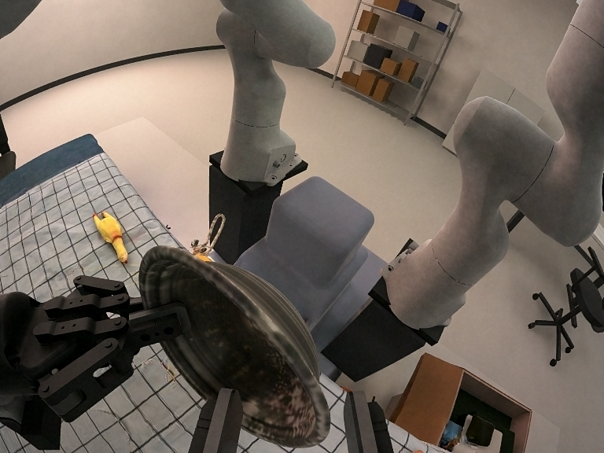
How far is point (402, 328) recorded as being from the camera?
0.465 m

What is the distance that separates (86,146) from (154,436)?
0.755 meters

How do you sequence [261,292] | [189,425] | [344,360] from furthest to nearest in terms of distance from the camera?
[344,360] > [189,425] > [261,292]

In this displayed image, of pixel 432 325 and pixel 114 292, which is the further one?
pixel 432 325

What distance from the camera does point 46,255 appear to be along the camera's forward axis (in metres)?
0.356

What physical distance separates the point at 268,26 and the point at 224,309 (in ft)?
1.338

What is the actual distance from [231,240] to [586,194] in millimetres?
775

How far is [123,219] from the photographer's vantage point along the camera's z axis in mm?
469

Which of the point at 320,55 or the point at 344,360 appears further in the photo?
the point at 344,360

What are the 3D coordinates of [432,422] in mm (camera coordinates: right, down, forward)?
(348, 524, 527)

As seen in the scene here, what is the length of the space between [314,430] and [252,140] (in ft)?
1.774

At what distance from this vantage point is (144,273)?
12.7 cm

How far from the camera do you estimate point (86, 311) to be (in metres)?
0.133

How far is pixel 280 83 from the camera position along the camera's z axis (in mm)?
495

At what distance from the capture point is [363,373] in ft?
2.072

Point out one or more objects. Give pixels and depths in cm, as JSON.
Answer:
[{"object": "yellow tape measure", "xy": [197, 249], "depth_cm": 44.8}, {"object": "bowl", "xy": [278, 388], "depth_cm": 15.2}, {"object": "yellow rubber chicken", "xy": [110, 228], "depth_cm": 41.9}]

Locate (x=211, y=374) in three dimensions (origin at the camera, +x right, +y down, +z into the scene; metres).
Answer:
(-0.064, 0.104, 0.162)

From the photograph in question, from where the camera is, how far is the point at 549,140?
219mm
